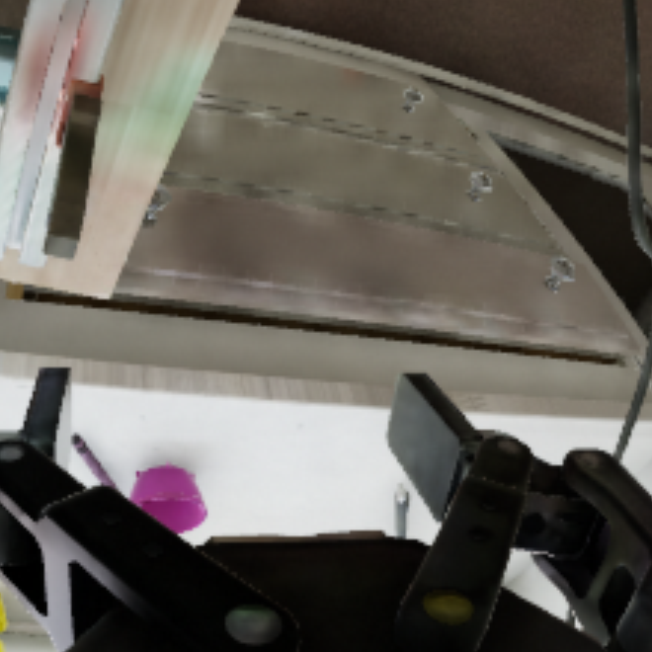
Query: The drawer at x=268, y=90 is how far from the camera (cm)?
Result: It's roughly 87.2 centimeters from the lens.
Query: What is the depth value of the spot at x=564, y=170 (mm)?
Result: Somewhere near 1200 millimeters.
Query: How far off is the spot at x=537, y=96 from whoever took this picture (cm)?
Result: Approximately 134.6 centimeters.
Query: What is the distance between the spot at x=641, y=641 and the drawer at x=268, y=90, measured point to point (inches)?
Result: approx 34.4 inches
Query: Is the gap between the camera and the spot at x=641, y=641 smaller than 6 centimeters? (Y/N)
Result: N.
